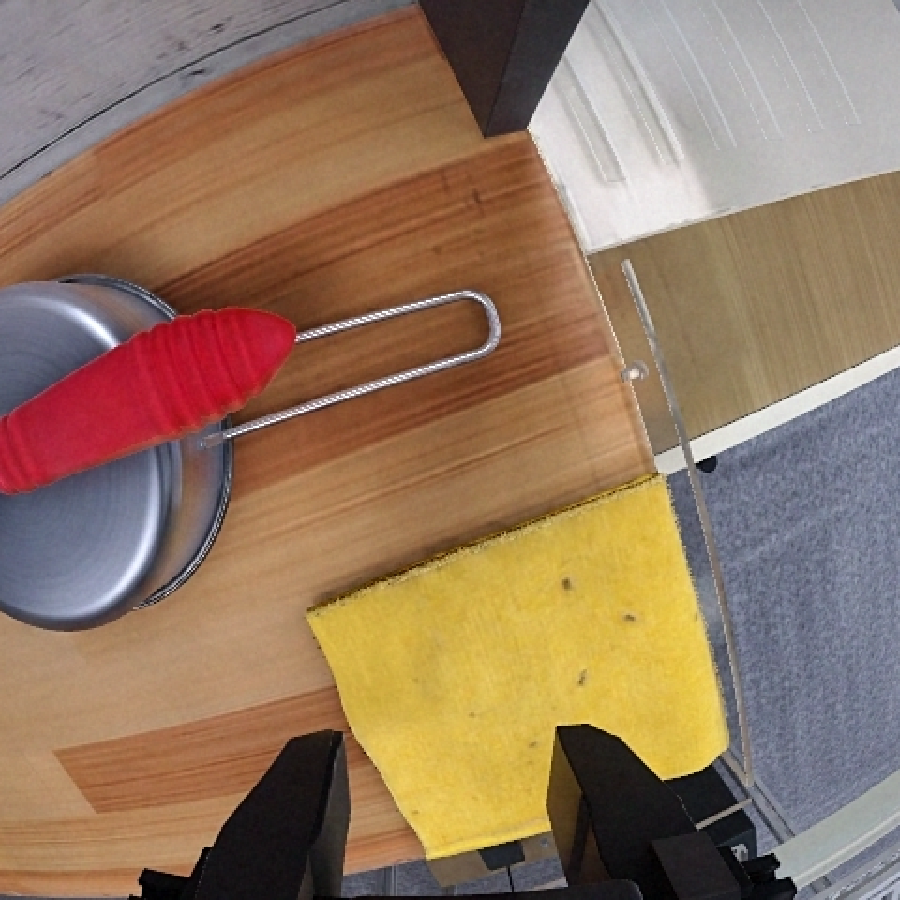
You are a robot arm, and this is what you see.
To bring the tool in line with the fork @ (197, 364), nudge it left.
For the arm to point straight at the silver metal vessel @ (32, 567), its up/down shift in the gripper's own frame is 0.04 m up.
Comparing the yellow cloth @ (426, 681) with the spot at (139, 302), the fingertips are nearer to the yellow cloth.
To be in line with the silver metal vessel @ (32, 567), the fingertips should slide 0.10 m left.
The fork has a depth from the camera of 0.11 m.
Relative to the end effector, the spot at (529, 621) falls on the right.
To line up on the fork, the camera view shows the gripper should go up.
